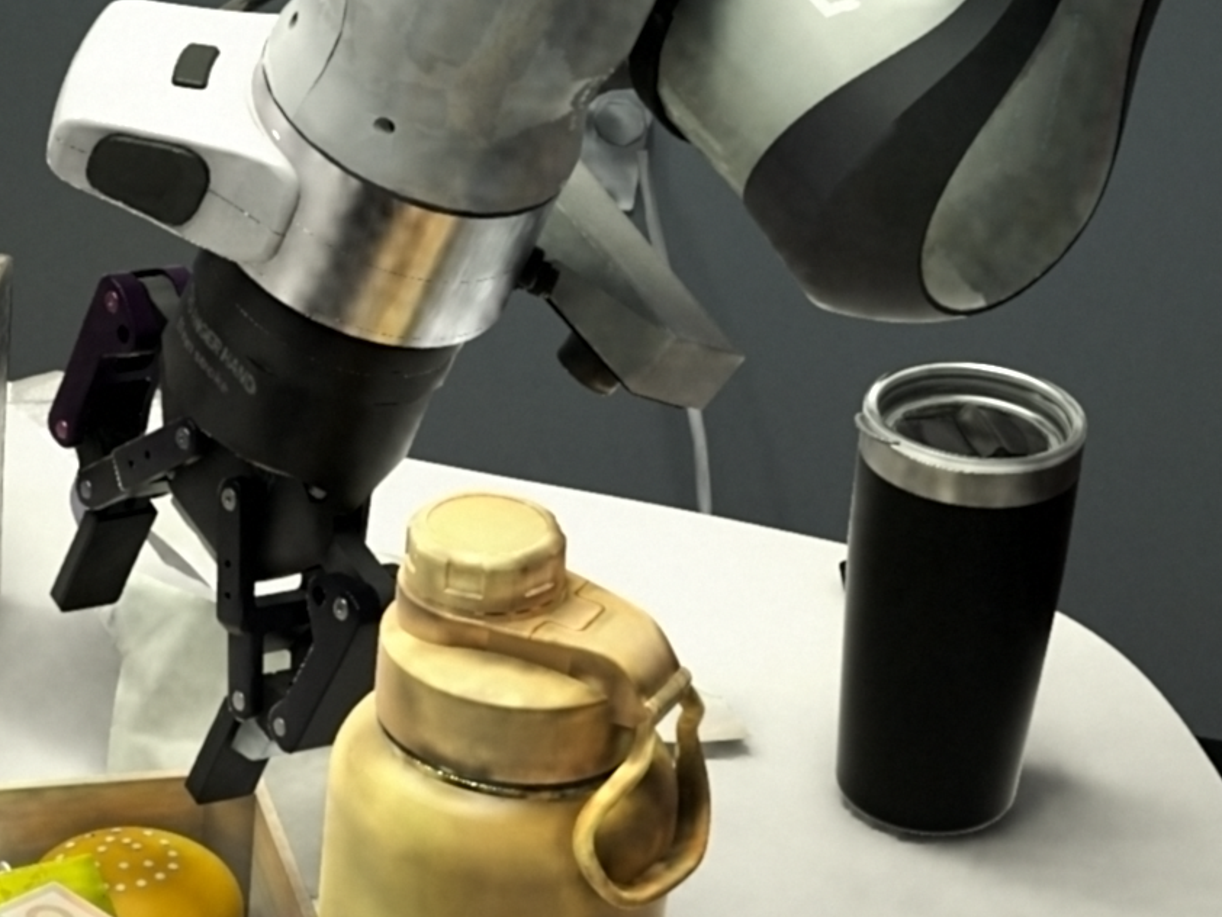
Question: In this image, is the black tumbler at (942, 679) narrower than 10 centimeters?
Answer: Yes

